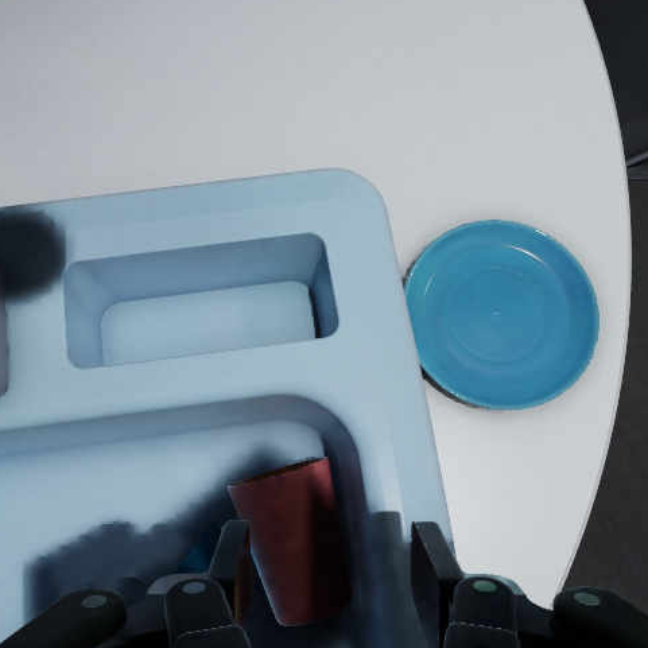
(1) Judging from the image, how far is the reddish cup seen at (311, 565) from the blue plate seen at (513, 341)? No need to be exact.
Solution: 16 centimeters
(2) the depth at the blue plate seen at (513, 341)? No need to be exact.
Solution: 31 centimeters
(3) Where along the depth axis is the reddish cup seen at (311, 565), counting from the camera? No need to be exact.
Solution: 21 centimeters
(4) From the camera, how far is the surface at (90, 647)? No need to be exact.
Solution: 11 centimeters
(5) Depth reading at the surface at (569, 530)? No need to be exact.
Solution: 29 centimeters
